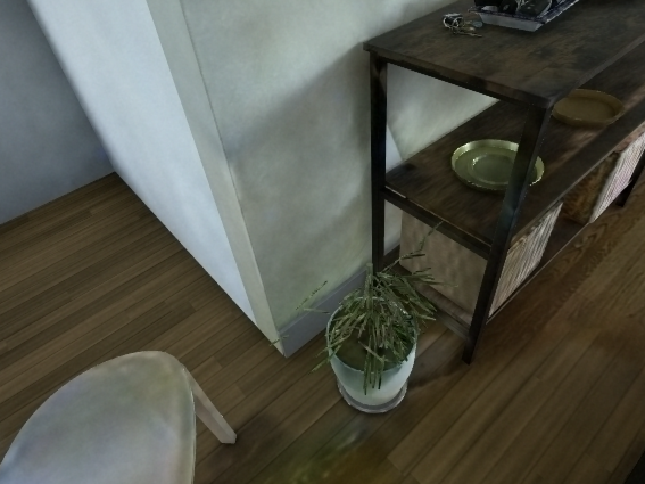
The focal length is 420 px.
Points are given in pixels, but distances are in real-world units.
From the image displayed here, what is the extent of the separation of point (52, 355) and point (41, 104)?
38.61 inches

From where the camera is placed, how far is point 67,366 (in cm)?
122.6

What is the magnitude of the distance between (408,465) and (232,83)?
879 millimetres

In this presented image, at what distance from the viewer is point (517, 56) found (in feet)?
2.23

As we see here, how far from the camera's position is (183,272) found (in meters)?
1.45

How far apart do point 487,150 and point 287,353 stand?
2.444 ft

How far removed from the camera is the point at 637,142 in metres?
1.16

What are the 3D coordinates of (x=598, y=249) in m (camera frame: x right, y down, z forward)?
(0.874, 0.024, 1.359)

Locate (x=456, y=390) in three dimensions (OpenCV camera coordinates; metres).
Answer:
(0.337, 0.371, 1.081)

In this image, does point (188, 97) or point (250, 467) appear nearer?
point (188, 97)

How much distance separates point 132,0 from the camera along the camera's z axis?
26.70 inches

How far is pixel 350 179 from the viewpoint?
38.78 inches

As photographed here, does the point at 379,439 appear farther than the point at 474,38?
Yes

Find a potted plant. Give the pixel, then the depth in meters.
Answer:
[363, 355], 0.926 meters

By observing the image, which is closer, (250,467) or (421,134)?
(250,467)

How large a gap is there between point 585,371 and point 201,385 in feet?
3.25

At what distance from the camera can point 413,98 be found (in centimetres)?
98.8

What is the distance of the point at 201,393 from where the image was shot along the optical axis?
815 millimetres
